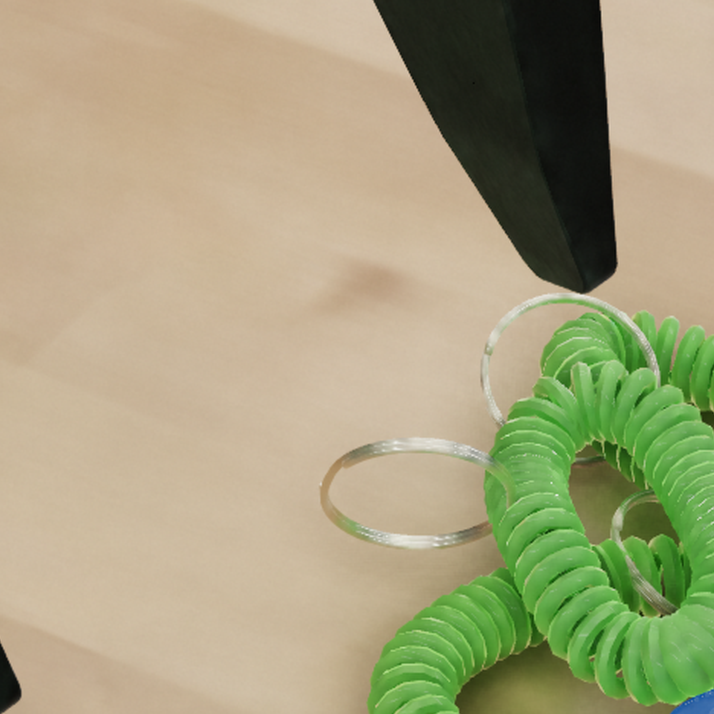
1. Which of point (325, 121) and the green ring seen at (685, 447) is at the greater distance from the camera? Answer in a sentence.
Point (325, 121), it's more distant.
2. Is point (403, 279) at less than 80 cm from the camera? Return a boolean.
true
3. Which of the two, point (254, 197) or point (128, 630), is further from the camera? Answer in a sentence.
Point (254, 197) sits farther back.
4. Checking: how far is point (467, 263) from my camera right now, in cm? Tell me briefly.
About 62 cm from the camera.
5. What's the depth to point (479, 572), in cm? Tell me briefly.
Estimated at 56 cm.
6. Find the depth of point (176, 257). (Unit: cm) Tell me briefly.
Maybe 62 cm.
